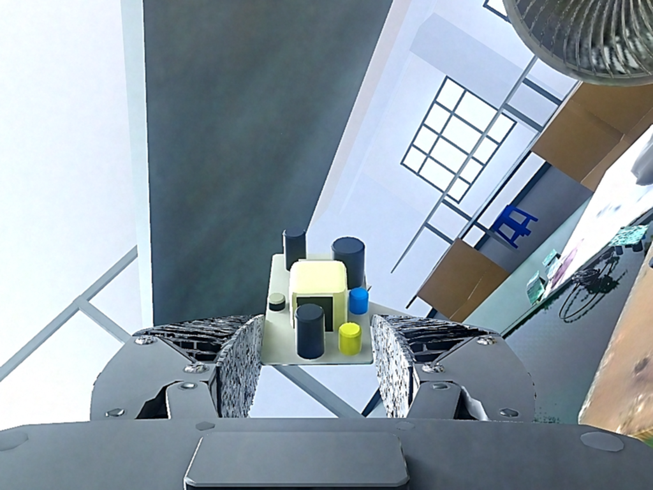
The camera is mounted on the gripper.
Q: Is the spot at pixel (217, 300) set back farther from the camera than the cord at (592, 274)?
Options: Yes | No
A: Yes
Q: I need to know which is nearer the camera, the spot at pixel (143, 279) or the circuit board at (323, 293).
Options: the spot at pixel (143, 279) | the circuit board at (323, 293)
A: the circuit board at (323, 293)
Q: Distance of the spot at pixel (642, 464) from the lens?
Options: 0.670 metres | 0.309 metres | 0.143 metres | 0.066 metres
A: 0.066 metres
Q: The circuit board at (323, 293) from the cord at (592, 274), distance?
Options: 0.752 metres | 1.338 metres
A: 0.752 metres
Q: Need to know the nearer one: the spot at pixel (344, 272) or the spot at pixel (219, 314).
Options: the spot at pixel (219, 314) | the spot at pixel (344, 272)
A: the spot at pixel (344, 272)
